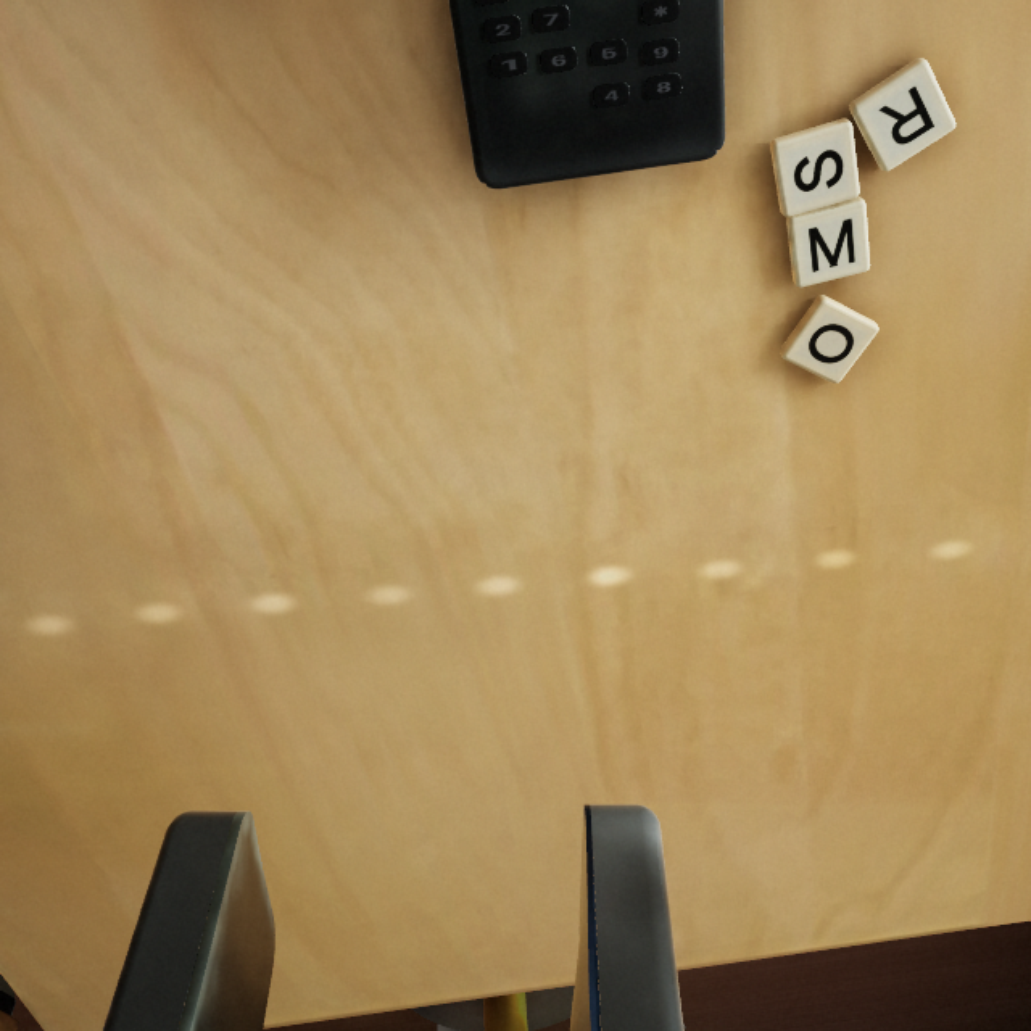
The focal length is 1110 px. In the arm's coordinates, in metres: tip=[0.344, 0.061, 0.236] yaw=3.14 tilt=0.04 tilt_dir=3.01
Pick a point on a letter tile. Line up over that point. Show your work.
Letter tile: at (840, 331)
Spot straight below the gripper: (447, 210)
Offset right in the image ~ 0.100 m
Offset up in the image ~ -0.031 m
Image right, in the arm's axes = (cos(yaw), sin(yaw)) = (cos(3.14), sin(3.14)) = (-1.000, 0.002)
Image up, in the arm's axes = (-sin(yaw), cos(yaw)) = (-0.002, -1.000)
Move = offset right * image right + offset up * image up = 0.100 * (-1.000, 0.002) + (-0.031) * (-0.002, -1.000) = (-0.100, 0.031) m
Target = tip + move = (0.344, 0.061) + (-0.100, 0.031) = (0.244, 0.092) m
Length of the move = sqrt((-0.100)**2 + 0.031**2) = 0.105 m
Lined up before moving (within 0.02 m)? 0.105 >= 0.02, so no
